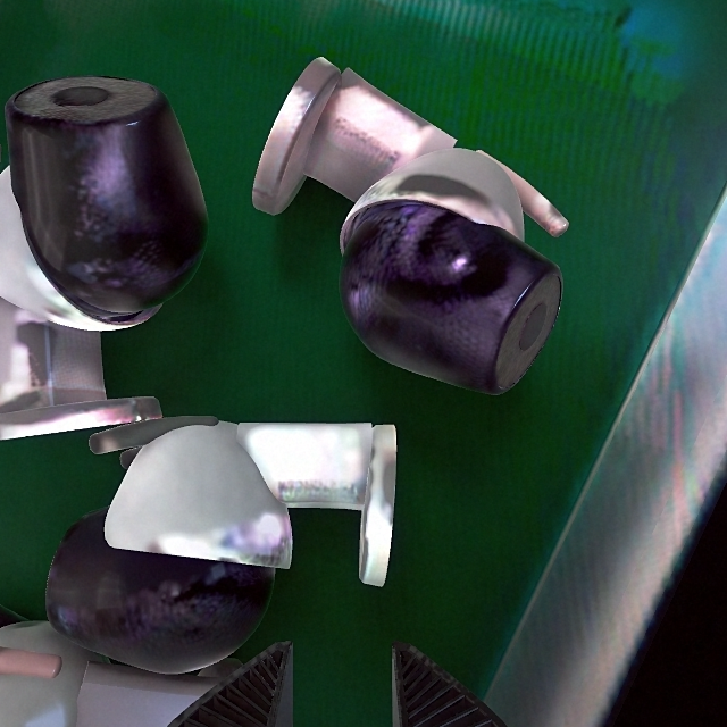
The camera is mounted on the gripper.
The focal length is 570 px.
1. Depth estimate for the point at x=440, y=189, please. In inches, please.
9.5 inches.
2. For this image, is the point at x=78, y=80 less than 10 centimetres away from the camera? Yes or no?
No
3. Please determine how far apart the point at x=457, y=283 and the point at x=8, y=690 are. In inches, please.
About 9.5 inches.
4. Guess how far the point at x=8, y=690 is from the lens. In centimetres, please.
The camera is 22.7 centimetres from the point at x=8, y=690.
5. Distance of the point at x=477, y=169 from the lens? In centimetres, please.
That's 25.7 centimetres.
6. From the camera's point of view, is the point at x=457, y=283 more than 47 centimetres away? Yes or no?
No
